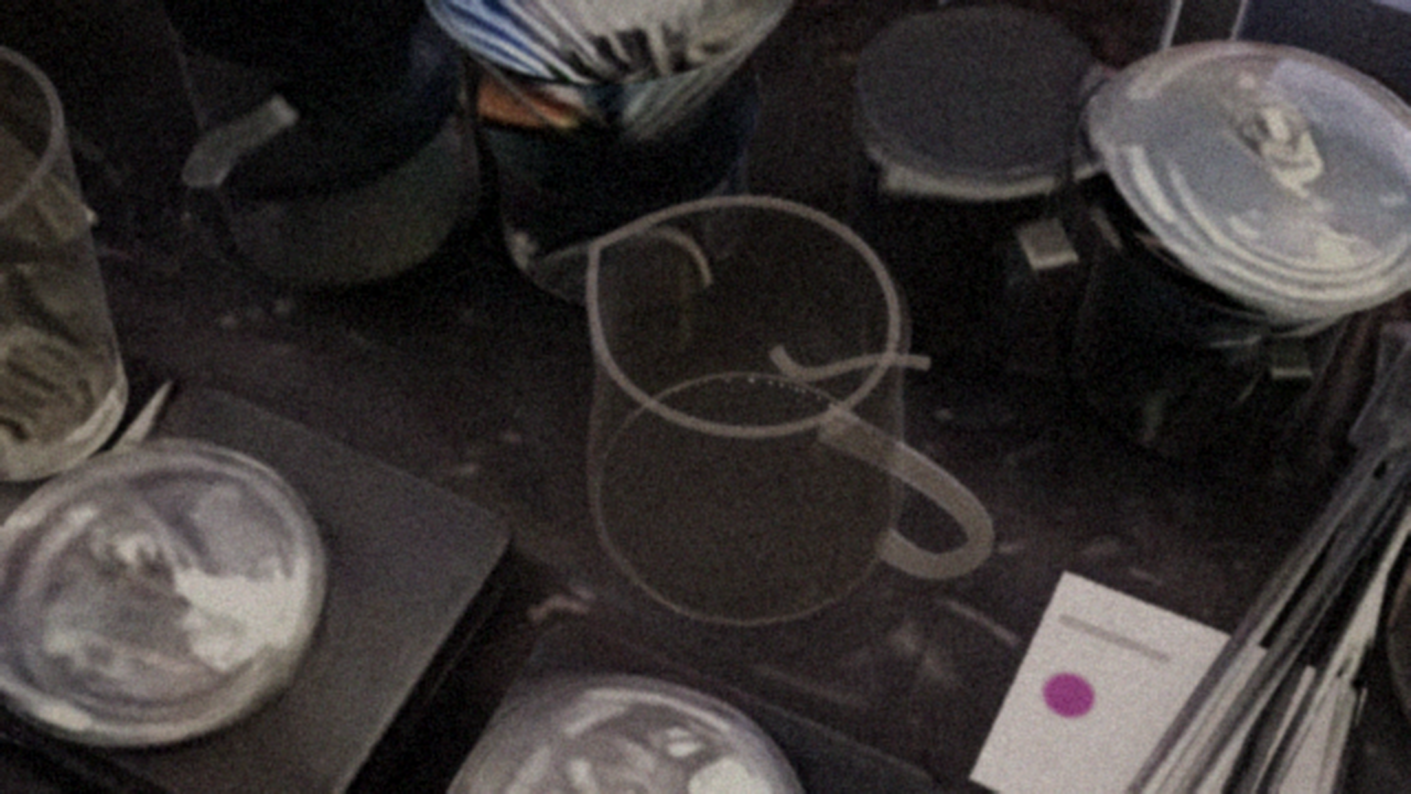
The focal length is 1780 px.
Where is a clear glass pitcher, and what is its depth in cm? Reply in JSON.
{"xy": [796, 437], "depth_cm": 60.2}
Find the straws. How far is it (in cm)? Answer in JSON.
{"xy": [1271, 700], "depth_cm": 53.4}
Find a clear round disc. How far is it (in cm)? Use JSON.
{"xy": [126, 594], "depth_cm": 51.8}
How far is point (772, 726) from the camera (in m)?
0.513
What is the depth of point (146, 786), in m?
0.502
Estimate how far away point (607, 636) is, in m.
0.531
